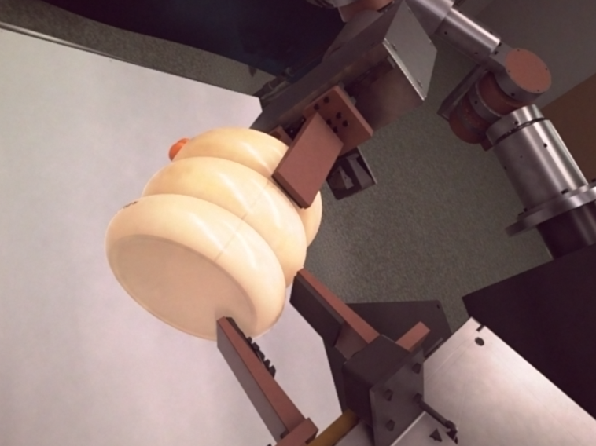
From the camera's viewpoint, the closer of point (557, 350) and point (298, 90) is point (298, 90).
Of point (535, 160) and point (102, 18), the one with the larger depth is point (102, 18).
Along the camera's viewing axis, point (34, 360) is 38.2cm out.
The actual distance between point (102, 18) and point (535, 160) is close to 144.2cm.
The distance from the camera to point (148, 280) is 23.2cm.
The distance between the lens and point (53, 403) is 37.6cm.
